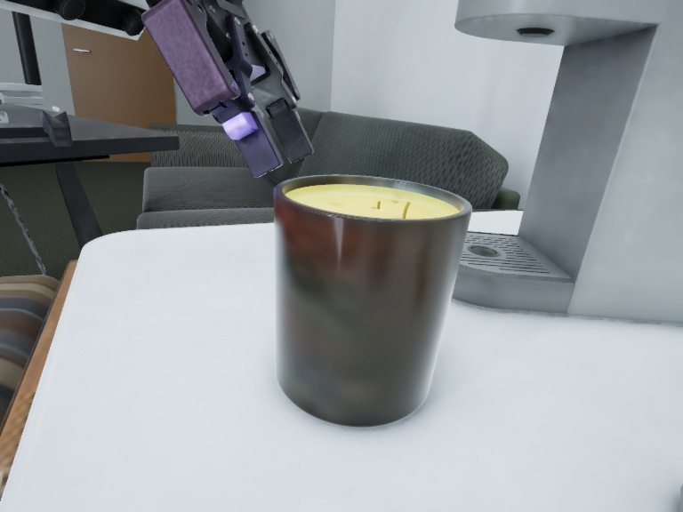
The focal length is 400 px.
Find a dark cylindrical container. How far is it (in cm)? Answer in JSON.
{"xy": [374, 301], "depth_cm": 15.8}
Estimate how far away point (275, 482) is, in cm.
15.8
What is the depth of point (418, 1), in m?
1.196
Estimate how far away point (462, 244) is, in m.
0.172
